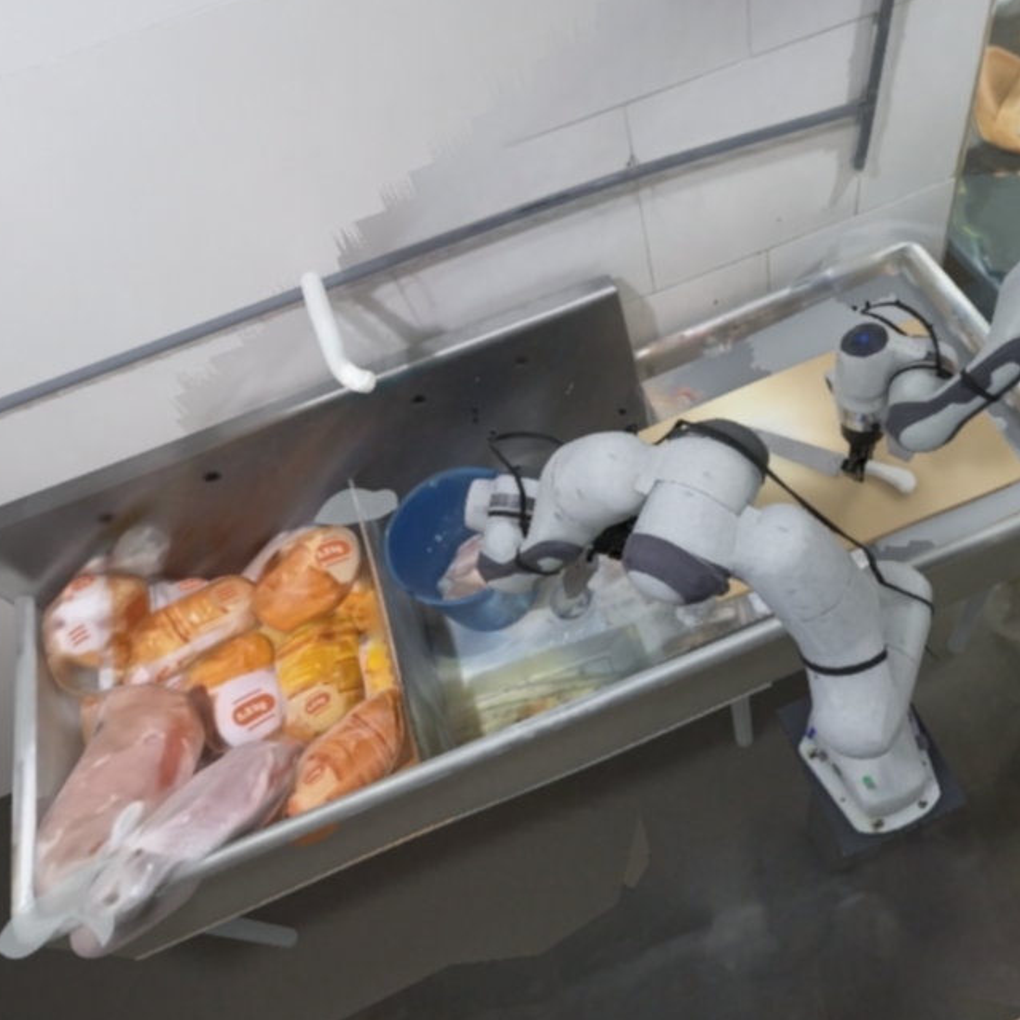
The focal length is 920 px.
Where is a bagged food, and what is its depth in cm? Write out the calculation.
Pixel: (96, 639)
Endpoints: (97, 575), (97, 694)
Span in pixels = 694 - 575 = 119 px
Physical span ~ 21.9 cm
Distance = focal length * physical span / span in pixels = 920 * 21.9 / 119 = 169.3 cm
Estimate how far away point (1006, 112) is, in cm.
212.9
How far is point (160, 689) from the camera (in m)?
1.63
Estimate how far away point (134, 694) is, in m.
1.63
